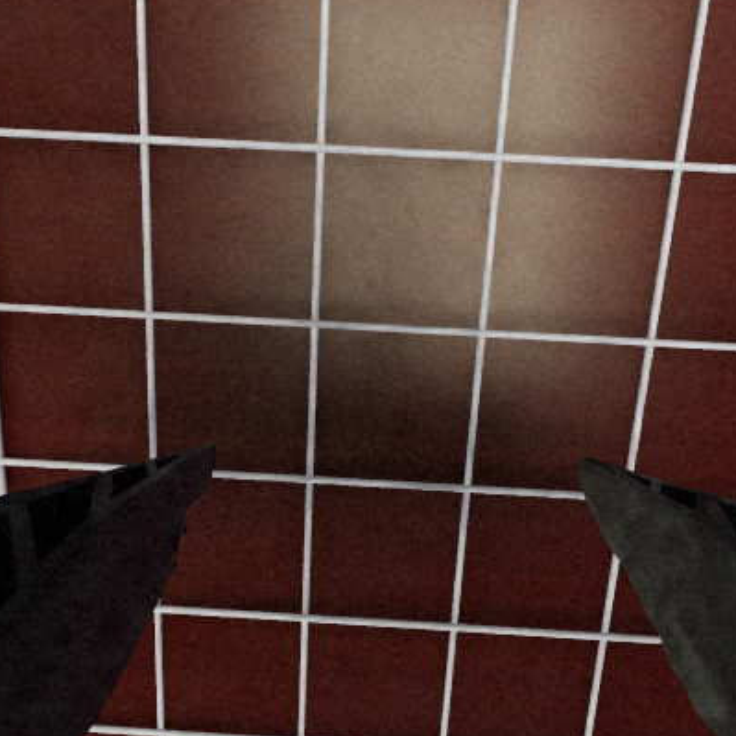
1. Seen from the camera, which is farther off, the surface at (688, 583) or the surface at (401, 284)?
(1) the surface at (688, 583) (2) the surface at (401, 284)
2
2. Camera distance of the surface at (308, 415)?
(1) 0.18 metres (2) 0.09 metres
1
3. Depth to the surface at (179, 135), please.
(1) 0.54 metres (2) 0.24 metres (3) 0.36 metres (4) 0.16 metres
4
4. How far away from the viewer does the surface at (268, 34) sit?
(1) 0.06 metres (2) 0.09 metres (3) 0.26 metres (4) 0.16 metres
4
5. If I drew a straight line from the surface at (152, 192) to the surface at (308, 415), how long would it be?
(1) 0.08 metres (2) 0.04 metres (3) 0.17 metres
1
